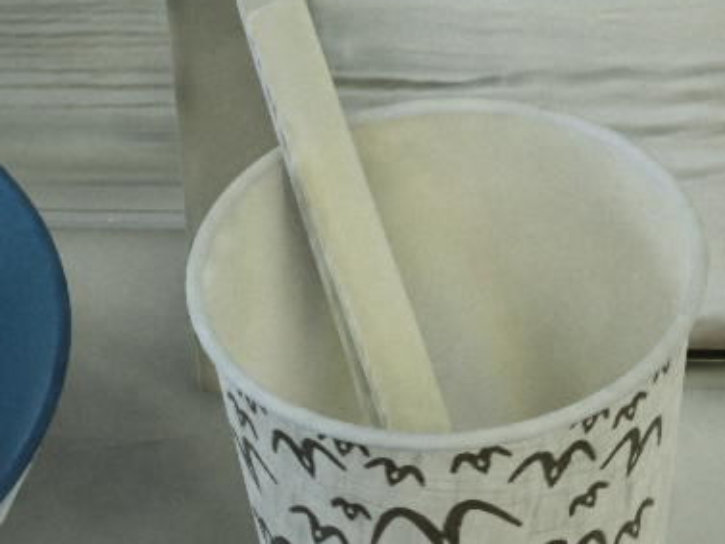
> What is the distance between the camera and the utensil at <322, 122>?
4.1 ft
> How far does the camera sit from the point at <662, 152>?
4.4 ft
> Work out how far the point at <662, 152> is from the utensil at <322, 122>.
0.4 ft
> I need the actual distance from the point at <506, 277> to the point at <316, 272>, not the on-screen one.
0.1 ft
